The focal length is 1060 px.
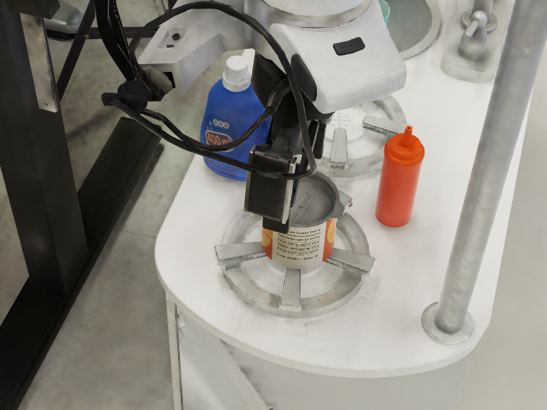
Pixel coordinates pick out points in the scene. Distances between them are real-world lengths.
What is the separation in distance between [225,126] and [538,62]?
0.345 m

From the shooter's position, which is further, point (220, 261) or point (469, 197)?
point (220, 261)

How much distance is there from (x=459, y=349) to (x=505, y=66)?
11.44 inches

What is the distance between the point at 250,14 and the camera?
2.346ft

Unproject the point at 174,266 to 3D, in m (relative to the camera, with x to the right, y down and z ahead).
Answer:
(-0.087, 0.054, 0.927)

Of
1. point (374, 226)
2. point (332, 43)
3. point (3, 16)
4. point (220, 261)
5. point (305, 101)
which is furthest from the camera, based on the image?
point (3, 16)

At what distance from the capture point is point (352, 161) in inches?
39.43

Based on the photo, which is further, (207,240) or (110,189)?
(110,189)

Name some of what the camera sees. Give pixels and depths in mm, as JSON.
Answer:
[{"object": "faucet handle", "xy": [477, 43], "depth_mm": 1081}, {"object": "can", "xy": [292, 248], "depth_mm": 877}, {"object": "red bottle", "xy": [401, 208], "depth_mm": 943}]

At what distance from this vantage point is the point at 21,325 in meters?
1.378

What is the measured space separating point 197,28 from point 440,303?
0.309 meters

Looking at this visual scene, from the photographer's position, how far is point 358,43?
691mm

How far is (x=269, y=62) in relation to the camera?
0.737 metres

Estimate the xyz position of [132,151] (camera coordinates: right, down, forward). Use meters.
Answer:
(-0.212, -0.081, 1.589)

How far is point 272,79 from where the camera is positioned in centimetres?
75.0

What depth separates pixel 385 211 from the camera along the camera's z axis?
95.1 cm

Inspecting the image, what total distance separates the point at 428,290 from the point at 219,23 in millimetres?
319

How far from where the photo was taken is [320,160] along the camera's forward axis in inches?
39.42
